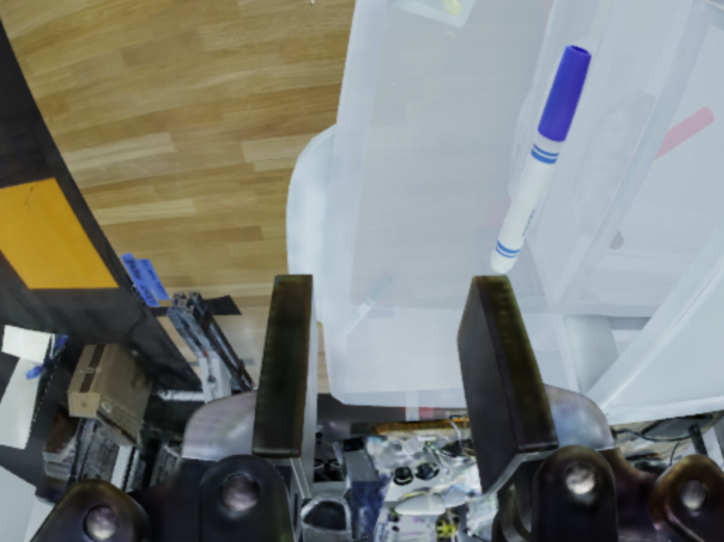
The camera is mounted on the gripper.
<question>what depth is point (503,456) at
In m, please. Just the number.</question>
<answer>0.064</answer>
<question>Could you figure out which of point (295,379) and point (16,24) is farther away?</question>
<answer>point (16,24)</answer>
<question>Compared to point (235,21), how much farther from the lens is point (103,175) (m)? Just the number.</question>
<answer>0.125</answer>
<question>Between point (688,289) and point (302,57), which is further from where the shot was taken?</question>
<answer>point (302,57)</answer>
